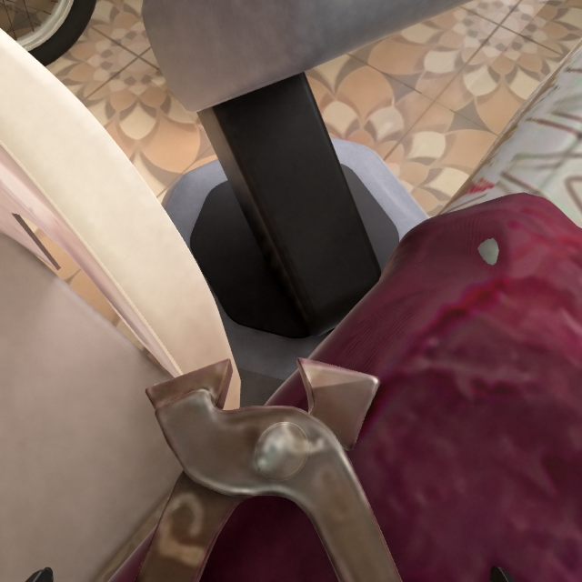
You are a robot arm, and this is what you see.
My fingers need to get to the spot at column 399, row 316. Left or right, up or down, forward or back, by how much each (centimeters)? 4.1 centimeters to the right, 1.9 centimeters up, 7.6 centimeters forward
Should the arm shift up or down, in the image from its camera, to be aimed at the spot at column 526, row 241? up
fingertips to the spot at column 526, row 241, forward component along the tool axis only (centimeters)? approx. 8.4 centimeters
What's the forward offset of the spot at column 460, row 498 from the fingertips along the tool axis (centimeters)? approx. 2.9 centimeters
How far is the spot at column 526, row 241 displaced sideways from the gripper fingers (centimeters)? 8.5 centimeters to the right
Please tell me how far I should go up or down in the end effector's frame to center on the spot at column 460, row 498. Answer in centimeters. 1.5 centimeters down
